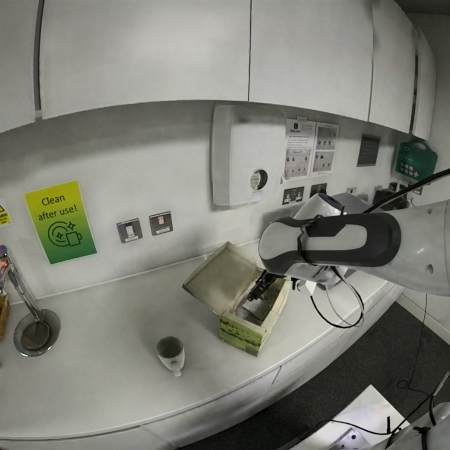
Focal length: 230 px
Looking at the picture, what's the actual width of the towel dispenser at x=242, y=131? 27 cm.
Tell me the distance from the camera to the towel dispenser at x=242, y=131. 68 cm.
